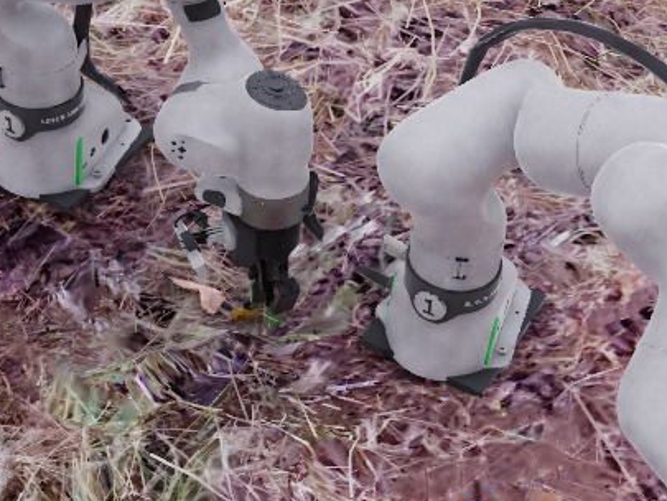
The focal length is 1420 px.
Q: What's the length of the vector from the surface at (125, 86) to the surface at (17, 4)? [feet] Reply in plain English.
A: A straight line from the surface at (125, 86) to the surface at (17, 4) would be 1.3 feet long.
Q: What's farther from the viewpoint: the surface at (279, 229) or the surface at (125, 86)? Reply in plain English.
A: As for the surface at (279, 229) and the surface at (125, 86), the farther away is the surface at (125, 86).
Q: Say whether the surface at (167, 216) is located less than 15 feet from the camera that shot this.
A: Yes.
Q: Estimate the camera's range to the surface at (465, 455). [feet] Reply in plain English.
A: The image puts the surface at (465, 455) at a depth of 5.5 feet.
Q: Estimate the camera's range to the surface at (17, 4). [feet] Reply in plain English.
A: The surface at (17, 4) has a depth from the camera of 5.9 feet.
